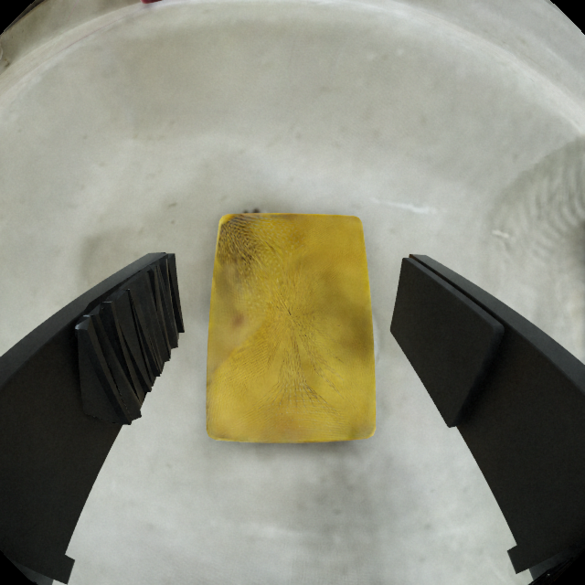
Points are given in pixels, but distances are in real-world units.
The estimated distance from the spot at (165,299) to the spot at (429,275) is 7.4 cm.
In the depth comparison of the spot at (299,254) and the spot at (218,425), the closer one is the spot at (218,425).
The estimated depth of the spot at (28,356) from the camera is 2.5 cm.
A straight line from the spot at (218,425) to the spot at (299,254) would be 8.3 cm long.
